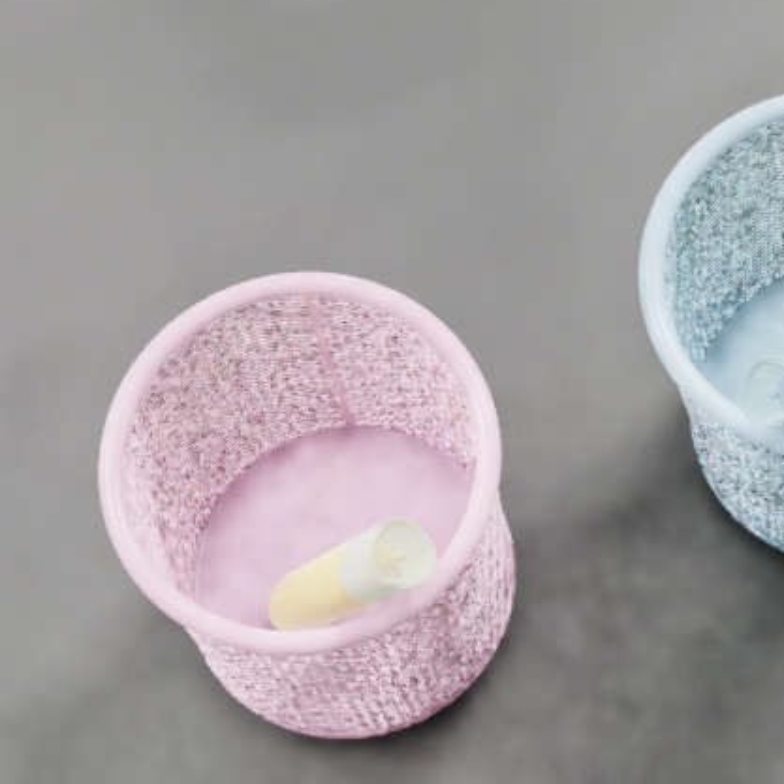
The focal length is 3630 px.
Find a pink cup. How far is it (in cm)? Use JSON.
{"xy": [256, 525], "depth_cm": 90.6}
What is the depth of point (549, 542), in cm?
90.3
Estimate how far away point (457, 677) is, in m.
0.880
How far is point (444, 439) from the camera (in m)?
0.899
